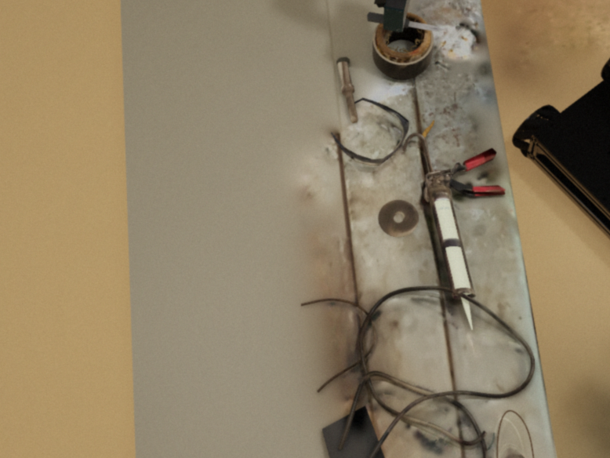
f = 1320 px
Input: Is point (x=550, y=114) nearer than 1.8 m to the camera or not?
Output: Nope.
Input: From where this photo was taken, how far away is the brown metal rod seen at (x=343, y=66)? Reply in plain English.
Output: Seen from the camera, the brown metal rod seen at (x=343, y=66) lies at a depth of 3.12 m.
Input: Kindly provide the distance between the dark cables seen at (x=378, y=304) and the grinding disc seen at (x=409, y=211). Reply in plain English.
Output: The estimated distance from the grinding disc seen at (x=409, y=211) to the dark cables seen at (x=378, y=304) is 0.24 m.
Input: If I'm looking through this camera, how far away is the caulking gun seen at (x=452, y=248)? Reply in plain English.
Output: The depth of the caulking gun seen at (x=452, y=248) is 2.90 m.
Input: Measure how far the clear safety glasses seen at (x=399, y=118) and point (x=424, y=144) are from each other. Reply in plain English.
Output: distance from the clear safety glasses seen at (x=399, y=118) to point (x=424, y=144) is roughly 0.08 m
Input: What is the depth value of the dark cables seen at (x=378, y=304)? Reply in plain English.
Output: The dark cables seen at (x=378, y=304) sits 2.89 m from the camera.
